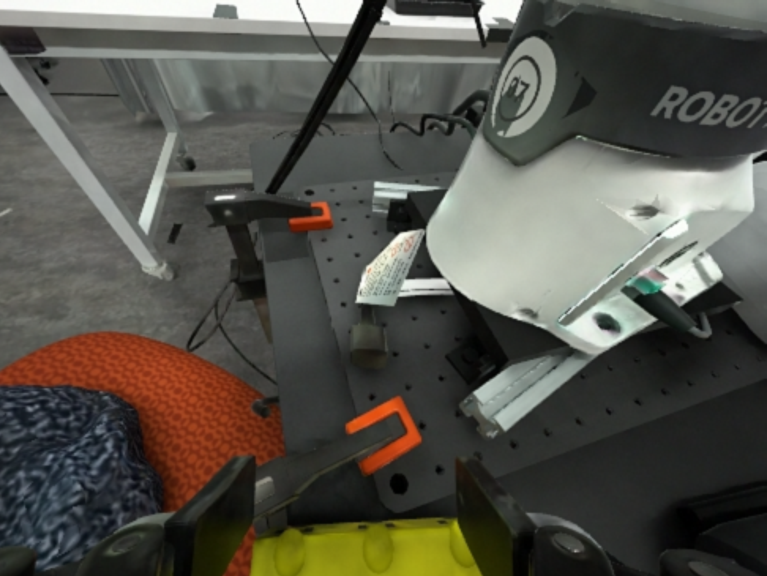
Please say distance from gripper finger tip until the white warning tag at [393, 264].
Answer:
12.3 cm
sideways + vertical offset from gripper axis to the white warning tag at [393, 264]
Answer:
Right by 2.2 cm, then up by 9.2 cm
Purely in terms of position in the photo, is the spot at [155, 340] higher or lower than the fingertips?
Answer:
Higher
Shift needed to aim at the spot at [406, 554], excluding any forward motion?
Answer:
Right by 2.1 cm, then down by 4.4 cm
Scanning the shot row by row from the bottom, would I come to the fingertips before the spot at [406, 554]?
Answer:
Nope
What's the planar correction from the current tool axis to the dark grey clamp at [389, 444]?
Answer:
Right by 1.8 cm, then down by 1.4 cm
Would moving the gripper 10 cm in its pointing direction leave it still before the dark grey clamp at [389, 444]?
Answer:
Nope
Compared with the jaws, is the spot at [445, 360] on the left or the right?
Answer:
Right
